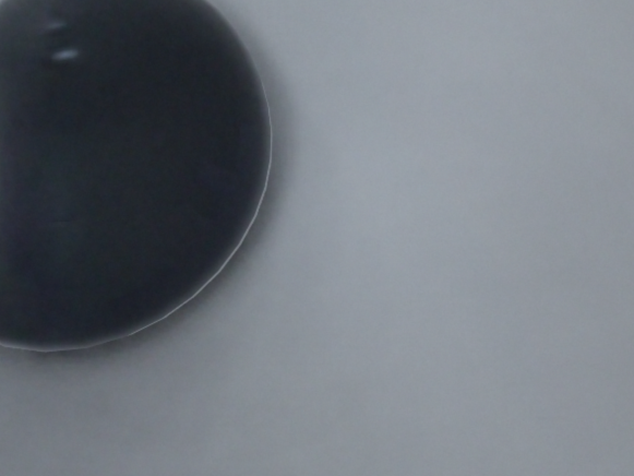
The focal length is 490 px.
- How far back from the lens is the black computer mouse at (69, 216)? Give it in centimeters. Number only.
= 8.5
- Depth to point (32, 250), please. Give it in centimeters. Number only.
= 8.4
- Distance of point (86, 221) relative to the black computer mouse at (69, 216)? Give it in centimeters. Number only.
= 0.3
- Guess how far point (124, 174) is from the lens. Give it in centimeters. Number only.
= 8.9
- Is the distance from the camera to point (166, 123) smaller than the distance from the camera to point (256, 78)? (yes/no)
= yes
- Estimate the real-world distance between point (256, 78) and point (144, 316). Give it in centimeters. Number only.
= 6.4
